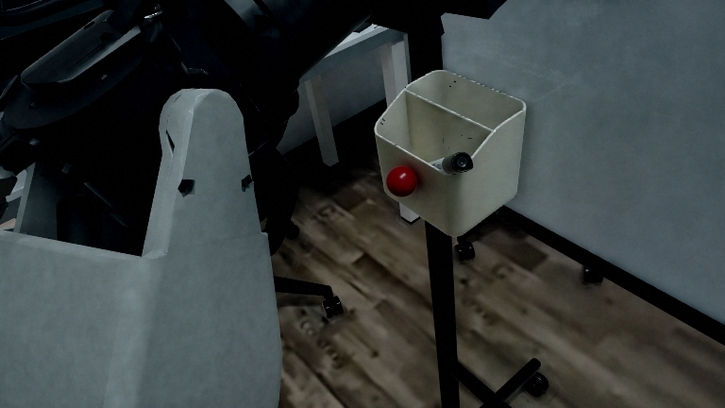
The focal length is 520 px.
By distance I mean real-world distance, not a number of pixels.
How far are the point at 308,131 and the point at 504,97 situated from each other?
171.9 centimetres

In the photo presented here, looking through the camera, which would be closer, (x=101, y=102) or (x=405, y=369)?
(x=101, y=102)

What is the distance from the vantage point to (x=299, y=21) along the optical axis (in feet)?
0.68

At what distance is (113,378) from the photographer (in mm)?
161

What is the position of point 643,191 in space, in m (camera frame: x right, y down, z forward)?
(0.232, -0.011, 0.429)

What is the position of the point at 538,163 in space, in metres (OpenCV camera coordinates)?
(0.173, -0.039, 0.508)

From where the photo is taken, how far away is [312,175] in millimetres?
2144

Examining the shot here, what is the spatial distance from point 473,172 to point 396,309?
113.8 centimetres

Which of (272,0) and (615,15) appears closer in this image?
(272,0)

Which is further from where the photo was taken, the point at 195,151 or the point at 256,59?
the point at 256,59

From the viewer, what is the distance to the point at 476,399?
1.30 m

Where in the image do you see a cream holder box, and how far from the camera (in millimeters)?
(407,135), 564 millimeters

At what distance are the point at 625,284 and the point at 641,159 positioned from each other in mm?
138

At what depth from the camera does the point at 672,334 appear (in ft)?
4.45

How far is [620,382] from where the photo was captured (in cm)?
127.6

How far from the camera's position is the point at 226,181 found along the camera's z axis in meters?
0.19

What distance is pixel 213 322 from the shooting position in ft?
0.63

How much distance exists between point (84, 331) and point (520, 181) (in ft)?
1.50
